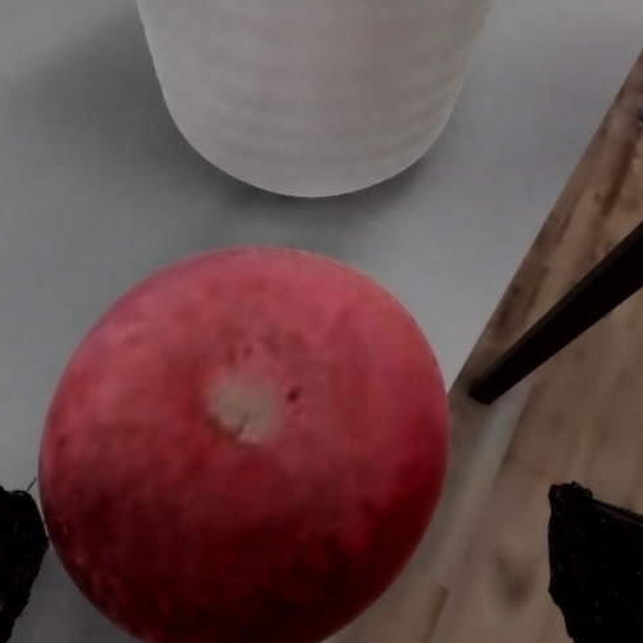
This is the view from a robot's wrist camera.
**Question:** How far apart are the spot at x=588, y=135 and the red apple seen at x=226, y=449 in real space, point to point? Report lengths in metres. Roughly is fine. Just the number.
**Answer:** 0.20

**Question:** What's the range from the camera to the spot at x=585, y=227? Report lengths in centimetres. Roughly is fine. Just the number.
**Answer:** 118

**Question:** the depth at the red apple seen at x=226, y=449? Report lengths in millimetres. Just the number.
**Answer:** 65

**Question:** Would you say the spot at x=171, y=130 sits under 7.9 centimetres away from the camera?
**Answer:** Nope.

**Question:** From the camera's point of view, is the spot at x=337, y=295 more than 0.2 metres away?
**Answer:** Nope.

